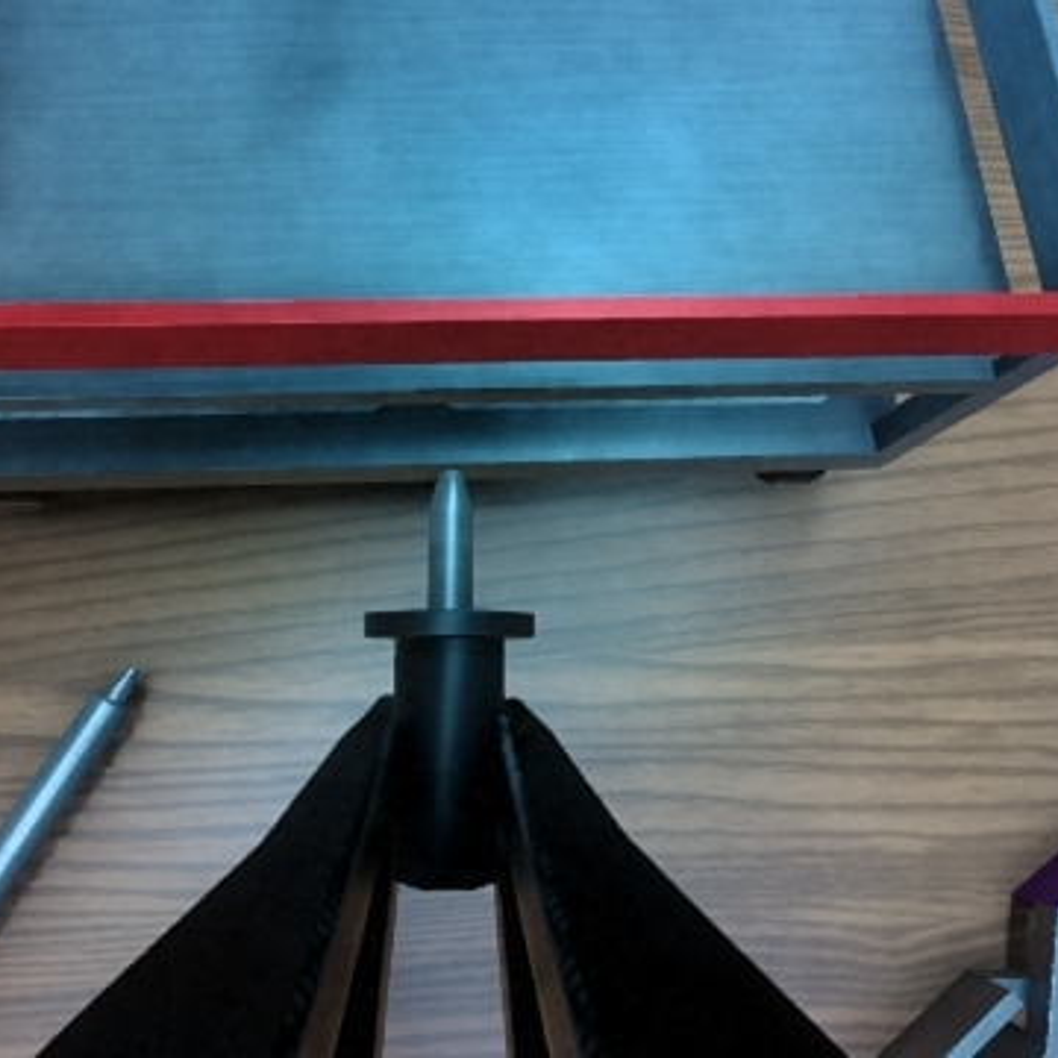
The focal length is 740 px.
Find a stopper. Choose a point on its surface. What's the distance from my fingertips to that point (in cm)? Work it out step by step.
Where the fingertips would meet: at (448, 734), depth ~ 9.5 cm
Stopper: at (442, 794), depth ~ 8.1 cm
Ahead = object depth - fingertip depth = 8.1 - 9.5 = -1.4 cm
Right of the fingertips ~ 0.0 cm
Down from the fingertips ~ 0.3 cm
Distance = sqrt(ahead**2 + right**2 + down**2) = sqrt((-1.4)**2 + 0.0**2 + 0.3**2) = 1.4 cm
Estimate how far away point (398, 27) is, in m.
0.155
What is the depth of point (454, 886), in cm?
7.9
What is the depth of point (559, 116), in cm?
15.1
